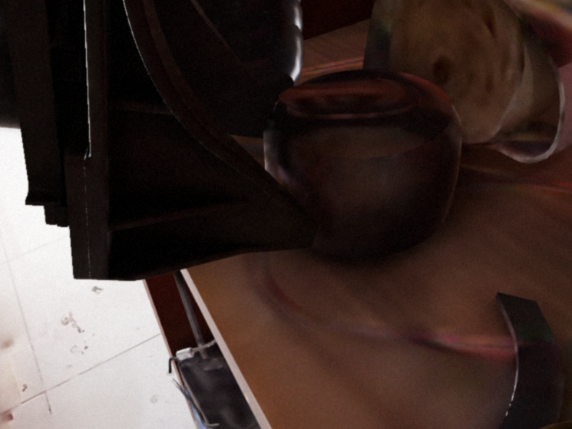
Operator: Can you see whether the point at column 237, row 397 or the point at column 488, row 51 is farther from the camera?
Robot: the point at column 237, row 397
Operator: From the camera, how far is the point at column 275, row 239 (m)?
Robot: 0.187 metres
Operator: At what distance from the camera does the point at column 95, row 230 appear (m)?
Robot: 0.144 metres
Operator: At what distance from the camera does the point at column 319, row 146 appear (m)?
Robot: 0.184 metres
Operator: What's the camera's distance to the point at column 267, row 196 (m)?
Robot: 0.172 metres
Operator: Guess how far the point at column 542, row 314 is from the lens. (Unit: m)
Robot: 0.183 metres
